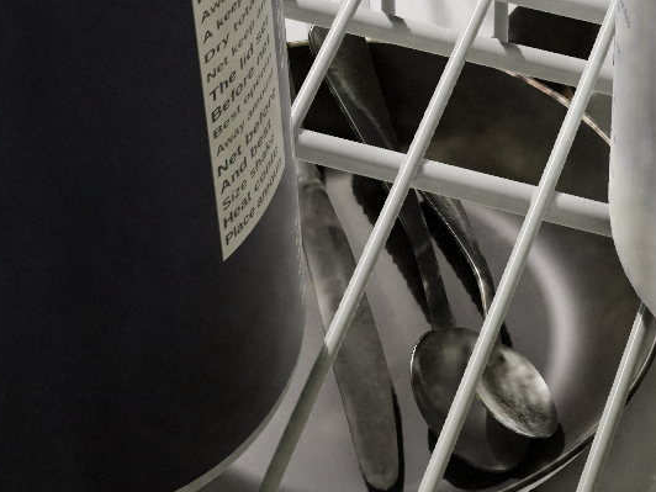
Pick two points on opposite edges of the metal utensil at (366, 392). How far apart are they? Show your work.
Real span ≈ 1.6 cm
Edges: (341, 399), (390, 386)
Span in the image = sqrt((390 - 341)^2 + (399 - 386)^2) = 51 px
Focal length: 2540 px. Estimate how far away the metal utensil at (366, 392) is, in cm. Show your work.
Distance from the camera = focal length * real span / span in the image = 2540 * 1.6 / 51 = 79.7 cm
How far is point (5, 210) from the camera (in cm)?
35.8
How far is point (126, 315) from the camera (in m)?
0.383
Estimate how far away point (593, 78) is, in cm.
49.3
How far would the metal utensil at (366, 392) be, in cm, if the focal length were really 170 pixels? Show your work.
Distance from the camera = focal length * real span / span in the image = 170 * 1.6 / 51 = 5.3 cm
